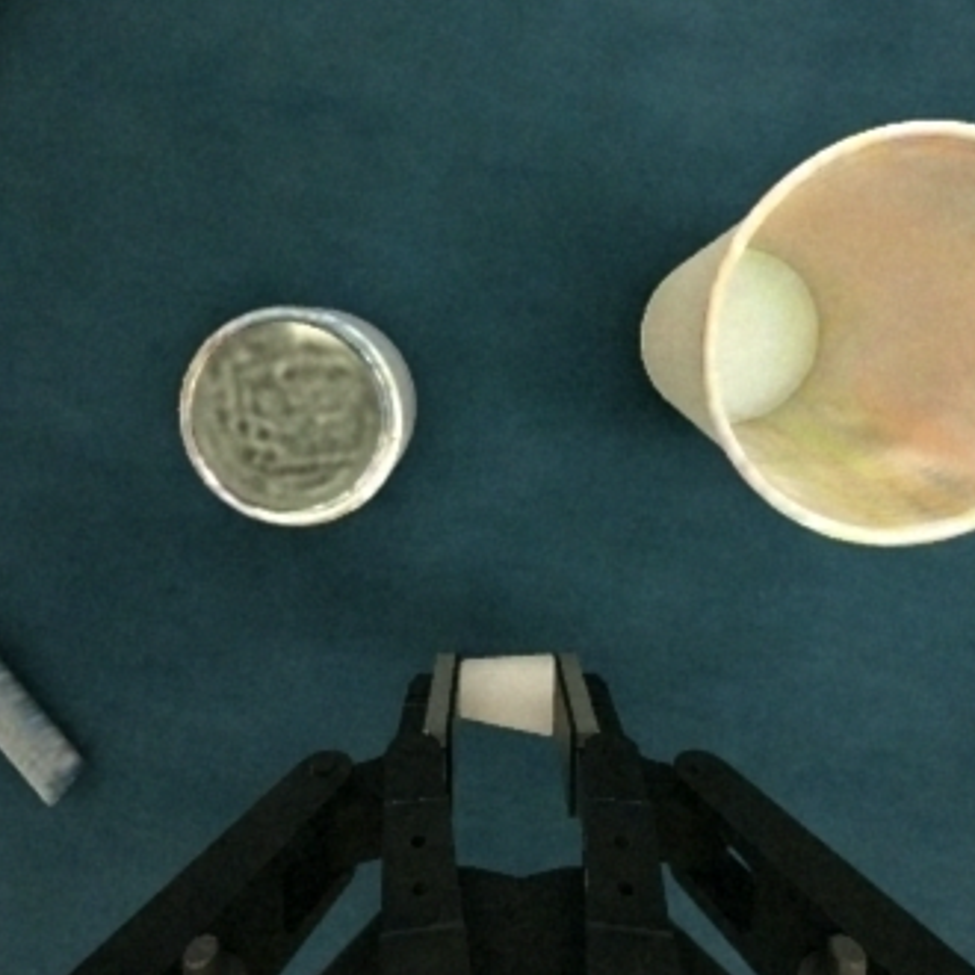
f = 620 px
The width of the small white jar near (x=335, y=400) is 61 millimeters.
The camera's distance to the small white jar near (x=335, y=400) comes out to 166 millimeters.
From where the picture was taken, the white paper cup is about 137 millimeters away.
